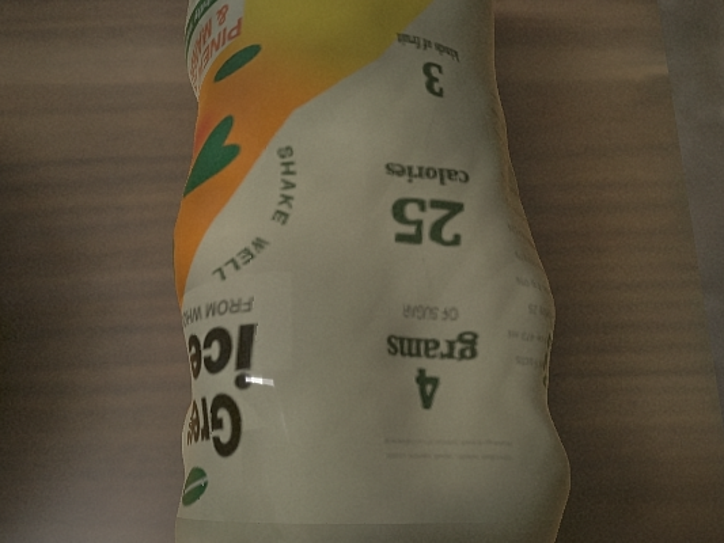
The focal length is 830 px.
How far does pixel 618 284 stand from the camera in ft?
0.647

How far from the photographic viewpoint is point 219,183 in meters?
0.138

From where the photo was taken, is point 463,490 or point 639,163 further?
point 639,163

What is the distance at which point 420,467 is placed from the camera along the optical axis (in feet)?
0.413

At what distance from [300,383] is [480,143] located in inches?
2.18

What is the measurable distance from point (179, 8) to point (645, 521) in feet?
0.582

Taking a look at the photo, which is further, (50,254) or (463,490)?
(50,254)

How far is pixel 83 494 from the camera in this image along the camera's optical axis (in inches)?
7.28

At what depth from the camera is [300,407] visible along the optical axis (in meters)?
0.123

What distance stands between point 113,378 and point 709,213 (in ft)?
0.488

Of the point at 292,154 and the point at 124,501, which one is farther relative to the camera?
the point at 124,501

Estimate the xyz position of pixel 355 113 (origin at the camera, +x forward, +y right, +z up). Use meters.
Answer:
(0.140, -0.001, 0.027)

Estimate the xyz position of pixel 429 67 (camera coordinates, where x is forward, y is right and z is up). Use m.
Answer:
(0.148, 0.012, 0.036)

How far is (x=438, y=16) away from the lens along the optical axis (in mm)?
155

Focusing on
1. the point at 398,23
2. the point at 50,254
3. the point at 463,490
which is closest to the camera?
the point at 463,490

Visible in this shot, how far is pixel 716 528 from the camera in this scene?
17.6 centimetres

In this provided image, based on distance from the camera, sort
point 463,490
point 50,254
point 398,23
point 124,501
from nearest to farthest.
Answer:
point 463,490, point 398,23, point 124,501, point 50,254

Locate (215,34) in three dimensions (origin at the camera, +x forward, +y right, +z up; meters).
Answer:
(0.155, -0.027, 0.044)

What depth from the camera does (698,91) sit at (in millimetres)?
216

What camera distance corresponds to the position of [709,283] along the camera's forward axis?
7.73 inches

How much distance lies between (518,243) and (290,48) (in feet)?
0.172
